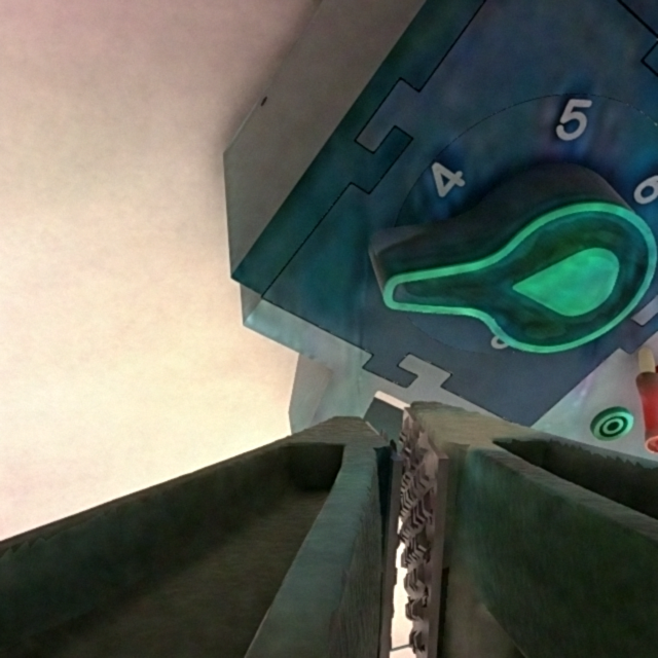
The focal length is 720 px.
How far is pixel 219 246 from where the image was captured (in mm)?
265

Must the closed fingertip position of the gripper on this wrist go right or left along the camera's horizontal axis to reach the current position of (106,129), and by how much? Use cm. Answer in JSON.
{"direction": "left", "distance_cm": 7.8}

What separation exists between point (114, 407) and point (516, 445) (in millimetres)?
273

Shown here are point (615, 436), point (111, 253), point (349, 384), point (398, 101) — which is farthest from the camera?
point (111, 253)

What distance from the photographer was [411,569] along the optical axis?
6.7cm

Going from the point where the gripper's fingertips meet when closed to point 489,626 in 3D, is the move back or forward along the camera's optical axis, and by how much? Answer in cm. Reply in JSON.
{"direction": "back", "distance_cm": 2.3}

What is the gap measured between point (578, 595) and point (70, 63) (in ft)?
0.749

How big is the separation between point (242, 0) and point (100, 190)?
79 millimetres

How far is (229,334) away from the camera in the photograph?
29.0cm

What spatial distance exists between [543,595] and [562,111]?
0.492ft

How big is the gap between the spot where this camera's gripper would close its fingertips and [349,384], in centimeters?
13.6

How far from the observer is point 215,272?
27.2 cm

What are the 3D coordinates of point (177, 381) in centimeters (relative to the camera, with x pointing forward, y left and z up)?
(30.1, 6.3, -2.2)

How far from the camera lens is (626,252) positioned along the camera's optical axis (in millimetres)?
166

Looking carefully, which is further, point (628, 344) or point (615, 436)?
point (615, 436)

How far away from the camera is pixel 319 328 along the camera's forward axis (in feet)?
0.633

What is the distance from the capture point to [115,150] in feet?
0.782

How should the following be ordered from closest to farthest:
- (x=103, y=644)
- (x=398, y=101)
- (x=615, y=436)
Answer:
(x=103, y=644) → (x=398, y=101) → (x=615, y=436)

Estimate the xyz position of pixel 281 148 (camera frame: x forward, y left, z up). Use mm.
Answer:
(188, 12, 47)

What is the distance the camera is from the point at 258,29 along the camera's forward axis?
0.222 metres

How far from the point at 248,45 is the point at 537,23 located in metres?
0.103

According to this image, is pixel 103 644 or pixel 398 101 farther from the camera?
pixel 398 101

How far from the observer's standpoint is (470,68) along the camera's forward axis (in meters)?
0.156

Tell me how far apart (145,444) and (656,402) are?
0.213 metres

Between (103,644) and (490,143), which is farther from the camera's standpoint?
(490,143)

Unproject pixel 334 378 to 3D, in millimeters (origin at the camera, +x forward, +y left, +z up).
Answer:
(204, -2, -14)

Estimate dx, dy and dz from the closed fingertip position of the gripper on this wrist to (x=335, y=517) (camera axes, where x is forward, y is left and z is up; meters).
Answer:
(-0.035, 0.006, 0.006)
